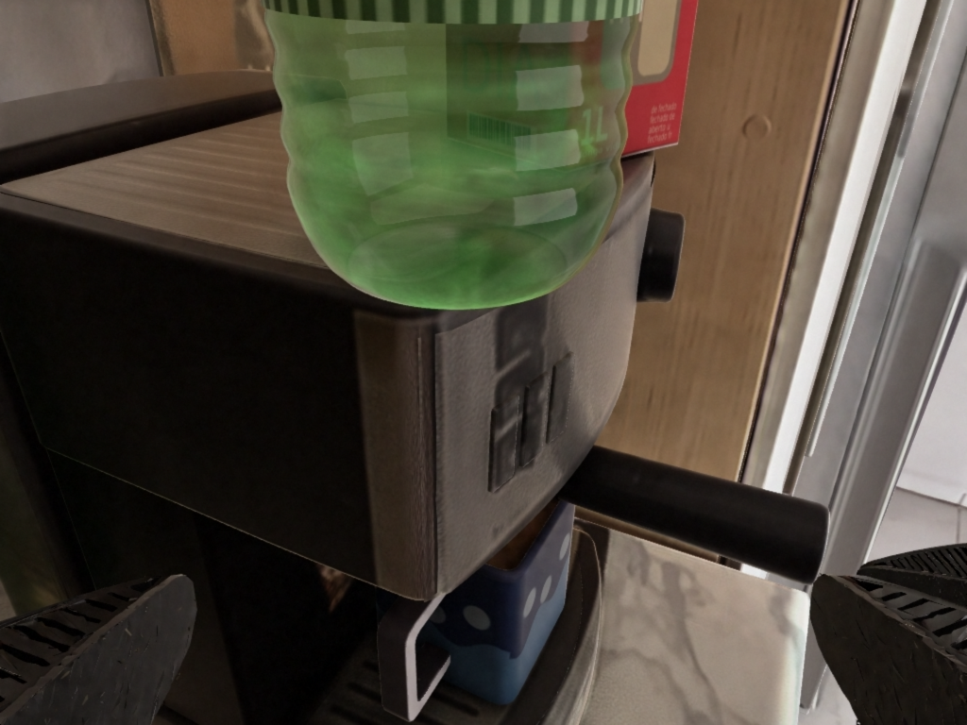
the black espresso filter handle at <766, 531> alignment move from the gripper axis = Right by 10 cm, down by 6 cm
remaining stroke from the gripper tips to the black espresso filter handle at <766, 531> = 12 cm
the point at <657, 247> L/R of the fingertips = Right
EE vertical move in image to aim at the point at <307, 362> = Up
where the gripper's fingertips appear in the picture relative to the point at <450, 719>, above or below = Above
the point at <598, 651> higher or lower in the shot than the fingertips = Lower
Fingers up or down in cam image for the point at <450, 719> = Down
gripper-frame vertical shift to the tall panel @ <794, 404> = Down by 9 cm
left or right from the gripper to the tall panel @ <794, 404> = Right
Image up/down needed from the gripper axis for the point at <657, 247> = Up
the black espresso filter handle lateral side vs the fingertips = Right
